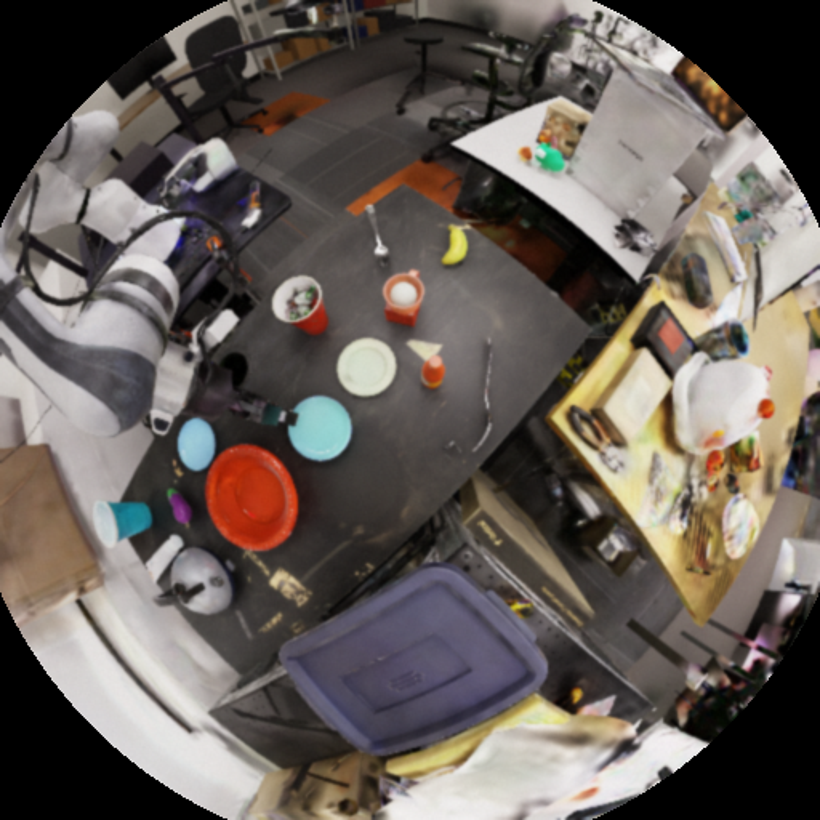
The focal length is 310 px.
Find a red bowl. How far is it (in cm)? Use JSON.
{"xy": [236, 492], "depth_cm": 48.1}
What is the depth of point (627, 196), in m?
0.561
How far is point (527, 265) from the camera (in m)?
1.306
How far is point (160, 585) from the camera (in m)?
0.465
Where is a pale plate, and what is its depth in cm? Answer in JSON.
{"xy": [378, 369], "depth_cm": 50.0}
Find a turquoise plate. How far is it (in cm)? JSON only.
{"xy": [322, 417], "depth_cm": 47.2}
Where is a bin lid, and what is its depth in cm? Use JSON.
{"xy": [391, 702], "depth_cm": 32.0}
